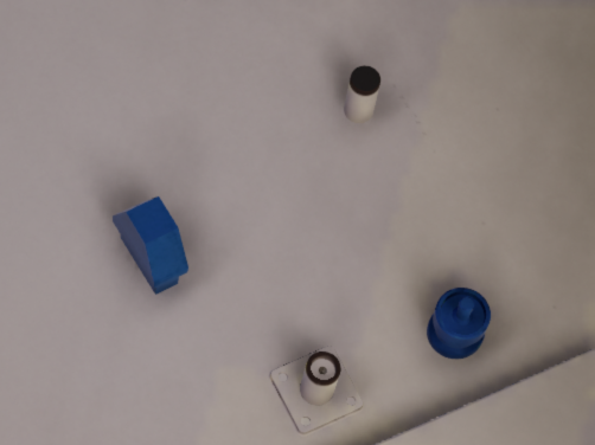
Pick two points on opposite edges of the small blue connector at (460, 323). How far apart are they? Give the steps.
True size ≈ 1.4 cm
Edges: (433, 311), (484, 335)
Size in the image = √((484 − 433)² + (335 − 311)²) = 56 px
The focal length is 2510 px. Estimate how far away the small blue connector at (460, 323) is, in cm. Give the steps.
Depth = focal length × true size ÷ size in the image = 2510 × 1.4 ÷ 56 = 62.8 cm
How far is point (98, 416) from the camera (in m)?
0.61
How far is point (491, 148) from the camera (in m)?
0.64
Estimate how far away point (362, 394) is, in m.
0.61
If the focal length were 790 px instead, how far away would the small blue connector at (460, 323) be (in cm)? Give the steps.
Depth = focal length × true size ÷ size in the image = 790 × 1.4 ÷ 56 = 19.8 cm
